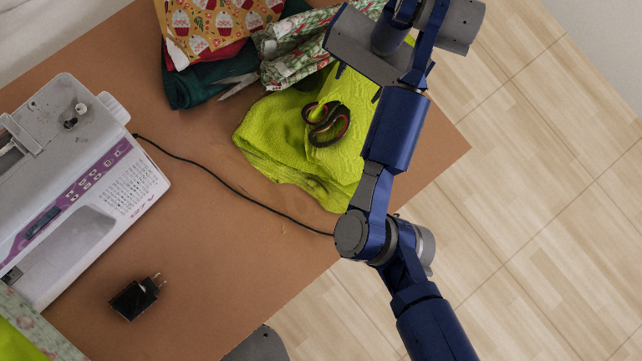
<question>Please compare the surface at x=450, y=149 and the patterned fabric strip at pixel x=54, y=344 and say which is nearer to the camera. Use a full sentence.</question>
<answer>Of the surface at x=450, y=149 and the patterned fabric strip at pixel x=54, y=344, the one in front from the camera's view is the patterned fabric strip at pixel x=54, y=344.</answer>
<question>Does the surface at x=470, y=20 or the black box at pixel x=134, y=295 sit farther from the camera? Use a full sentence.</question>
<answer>Comparing the black box at pixel x=134, y=295 and the surface at x=470, y=20, the more distant object is the black box at pixel x=134, y=295.</answer>
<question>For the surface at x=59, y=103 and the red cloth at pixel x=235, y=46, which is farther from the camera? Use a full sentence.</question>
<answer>When the surface at x=59, y=103 and the red cloth at pixel x=235, y=46 are compared by camera distance, the farther is the red cloth at pixel x=235, y=46.</answer>
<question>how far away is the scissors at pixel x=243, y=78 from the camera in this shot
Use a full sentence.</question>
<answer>From the viewpoint of this photo, the scissors at pixel x=243, y=78 are 1104 mm away.</answer>
